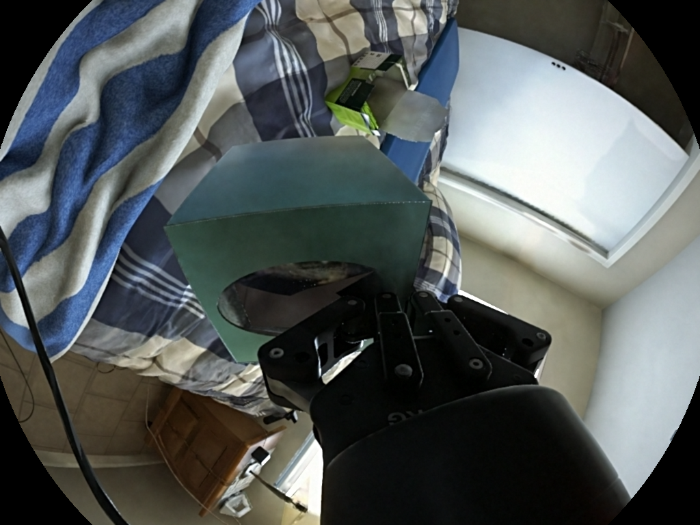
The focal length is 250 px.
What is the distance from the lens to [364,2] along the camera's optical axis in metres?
0.287

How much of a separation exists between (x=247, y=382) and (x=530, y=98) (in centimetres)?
158.6

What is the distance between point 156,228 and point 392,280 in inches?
9.70

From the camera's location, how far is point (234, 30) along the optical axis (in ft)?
0.405

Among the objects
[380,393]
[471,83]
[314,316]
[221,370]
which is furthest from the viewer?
[471,83]

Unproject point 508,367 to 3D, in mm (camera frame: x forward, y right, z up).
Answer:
(77, 60, -40)

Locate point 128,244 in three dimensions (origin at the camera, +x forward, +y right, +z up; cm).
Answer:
(18.9, -22.6, 1.9)

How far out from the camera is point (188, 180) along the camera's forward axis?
0.729 ft

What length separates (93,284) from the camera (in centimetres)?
15.5

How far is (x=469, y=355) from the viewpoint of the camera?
77mm

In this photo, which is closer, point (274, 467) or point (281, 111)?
point (281, 111)

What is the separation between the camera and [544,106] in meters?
0.786

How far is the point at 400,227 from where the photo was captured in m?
0.104

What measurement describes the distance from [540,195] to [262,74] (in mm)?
1567

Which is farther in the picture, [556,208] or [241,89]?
[556,208]

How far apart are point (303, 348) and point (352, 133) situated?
19.03 inches

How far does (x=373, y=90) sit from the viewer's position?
0.396 metres

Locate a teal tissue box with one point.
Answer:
(285, 217)
